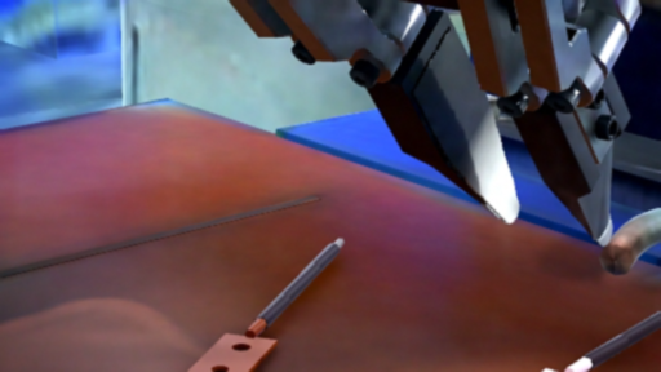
From the camera's viewpoint, the farther of the dark wire located at (619, 346) and point (333, 165) is point (333, 165).
The image puts point (551, 302) at a depth of 18.6 inches.
Between point (18, 184) and point (486, 190), the one more in the foreground is point (486, 190).
From where the picture was taken, point (342, 122) is about 25.3 inches away.
